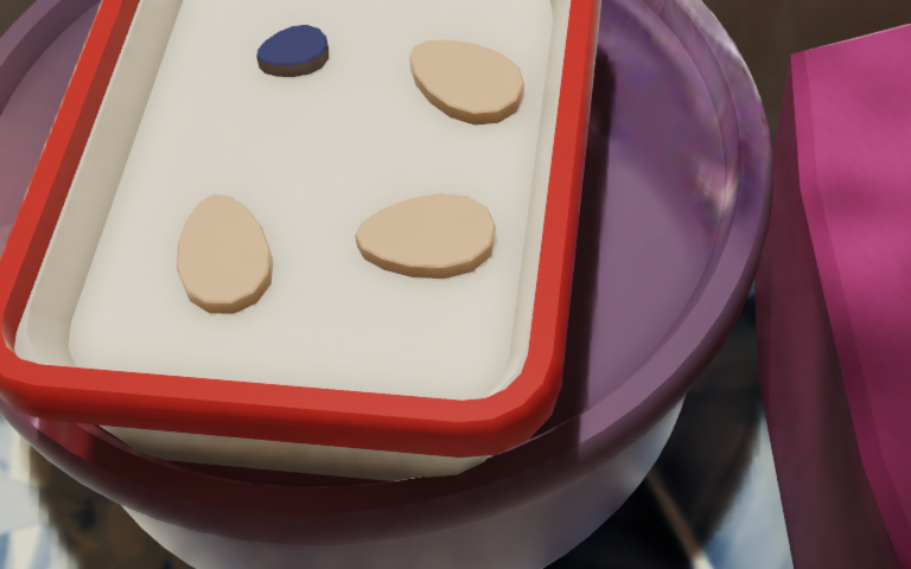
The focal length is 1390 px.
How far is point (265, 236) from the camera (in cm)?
25.7
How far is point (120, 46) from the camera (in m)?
0.28
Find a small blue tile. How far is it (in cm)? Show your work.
Pixel: (310, 45)
Edges: (257, 50), (328, 50)
Size in pixels = 328 - 257 = 71 px
Physical size ≈ 1.5 cm
Depth = focal length × physical size / size in pixels = 1390 × 1.5 / 71 = 29.4 cm
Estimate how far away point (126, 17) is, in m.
0.28
